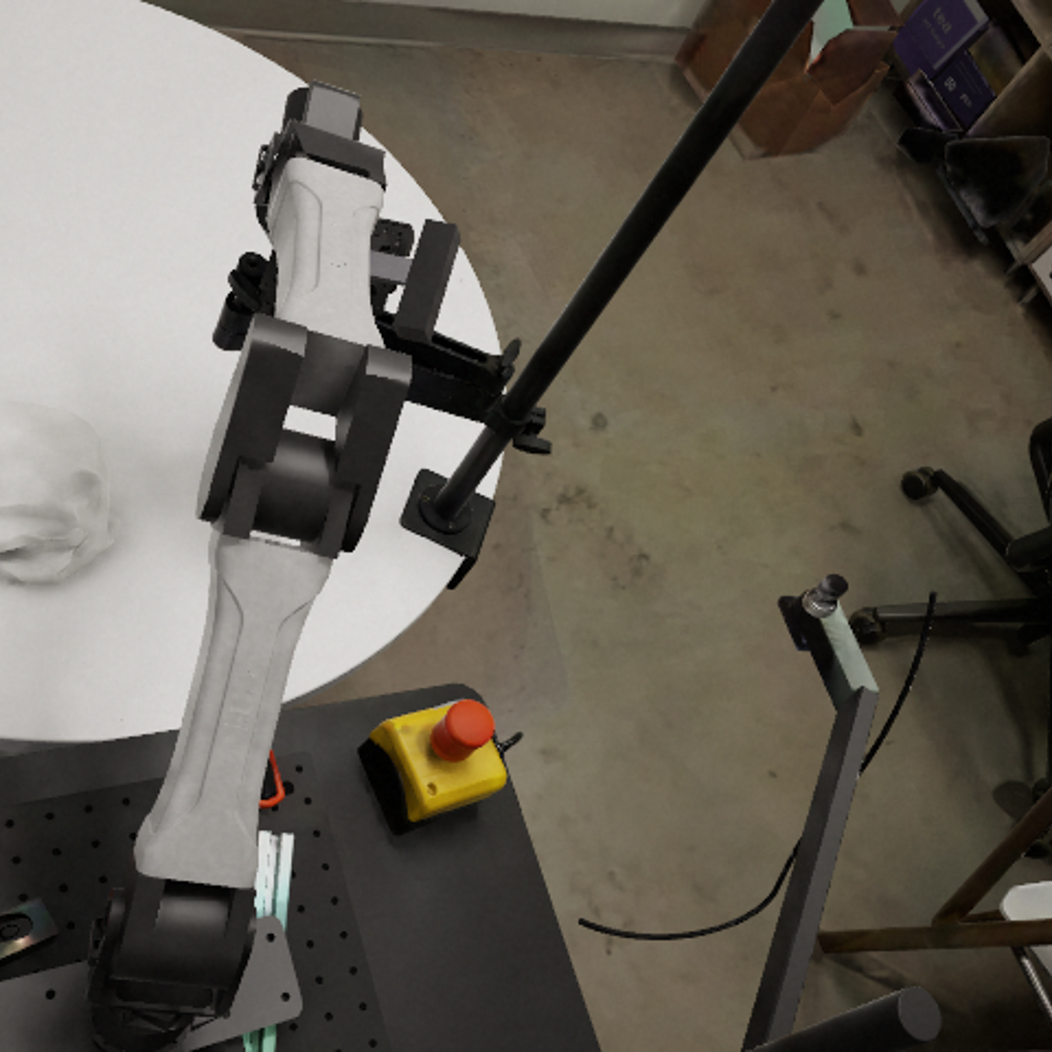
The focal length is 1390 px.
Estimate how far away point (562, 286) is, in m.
2.674
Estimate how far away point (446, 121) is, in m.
2.770
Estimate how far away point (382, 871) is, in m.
1.037
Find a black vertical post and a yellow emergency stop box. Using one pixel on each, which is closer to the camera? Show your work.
Black vertical post: pixel (524, 393), depth ≈ 122.2 cm
Yellow emergency stop box: pixel (399, 768), depth ≈ 103.1 cm
Compare the depths: 103.1 < 122.2
Answer: yellow emergency stop box
